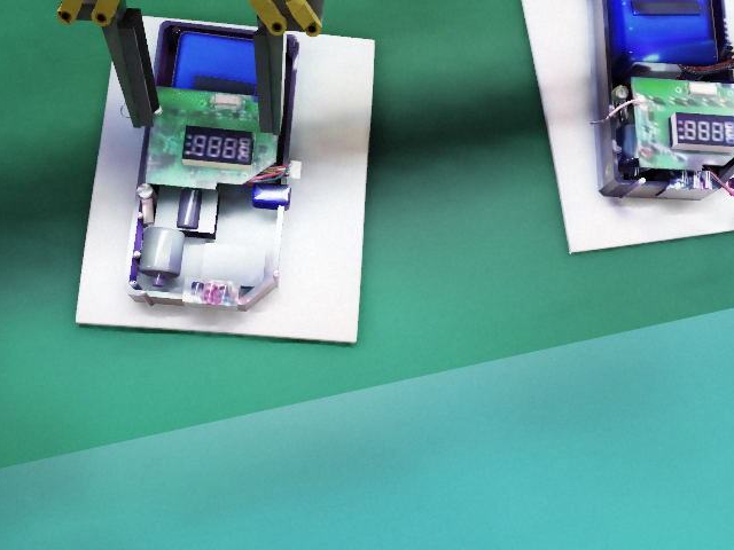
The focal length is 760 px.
Looking through the camera, the spot at (702, 518) is about 539 mm away.
The range from the camera to the green circuit board located at (195, 123) is 506 mm.
The estimated distance from the green circuit board located at (195, 123) to the spot at (715, 136) is 361 mm.
The distance from the spot at (702, 518) to the spot at (437, 513) is 188 mm.
Measured from the camera, the spot at (437, 513) is 518 mm away.
From the viewpoint of this photo, the spot at (142, 283) is 517 mm away.
